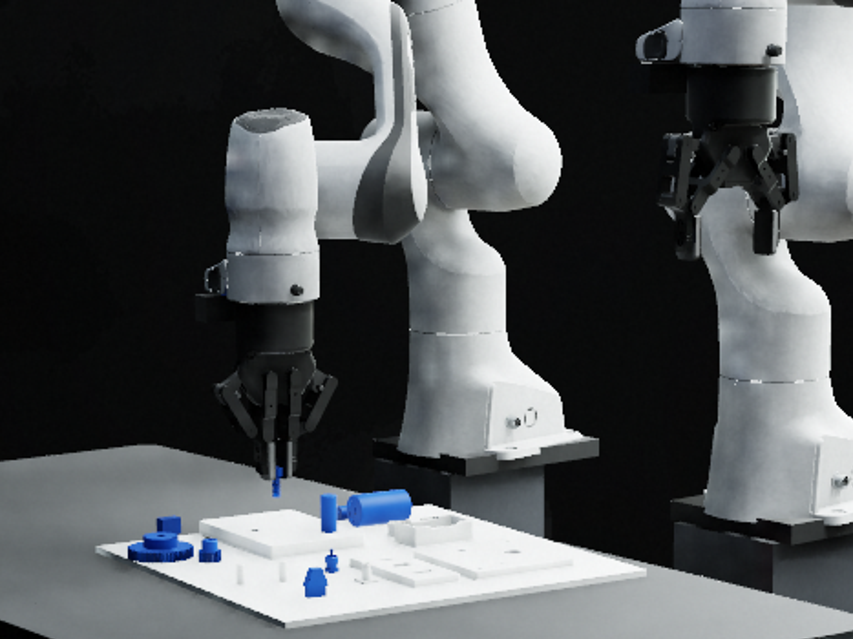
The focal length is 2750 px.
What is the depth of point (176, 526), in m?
2.680
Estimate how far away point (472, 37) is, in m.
3.031
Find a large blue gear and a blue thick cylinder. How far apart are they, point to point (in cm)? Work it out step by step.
Large blue gear: at (159, 552), depth ≈ 259.9 cm
Blue thick cylinder: at (366, 510), depth ≈ 274.5 cm
Gap across the image ≈ 19.7 cm
Depth gap = 274.5 - 259.9 = 14.6 cm
Total distance = sqrt(gap across the image^2 + depth gap^2) = sqrt(19.7^2 + 14.6^2) = 24.5 cm
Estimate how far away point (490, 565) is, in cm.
253.8
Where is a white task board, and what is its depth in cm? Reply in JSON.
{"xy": [393, 565], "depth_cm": 254.5}
